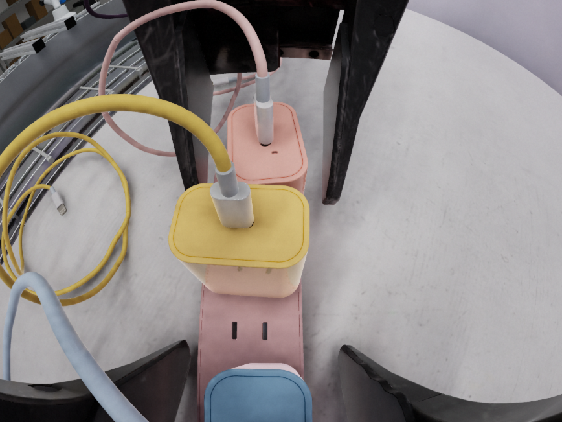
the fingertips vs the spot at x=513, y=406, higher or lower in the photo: higher
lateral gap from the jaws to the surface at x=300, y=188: right 15 mm
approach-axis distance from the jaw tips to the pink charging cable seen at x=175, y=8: 33 mm
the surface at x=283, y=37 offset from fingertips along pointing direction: 97 mm
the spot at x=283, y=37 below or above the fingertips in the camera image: above
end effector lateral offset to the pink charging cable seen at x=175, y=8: left 28 mm
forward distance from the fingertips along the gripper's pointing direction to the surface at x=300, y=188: 21 mm
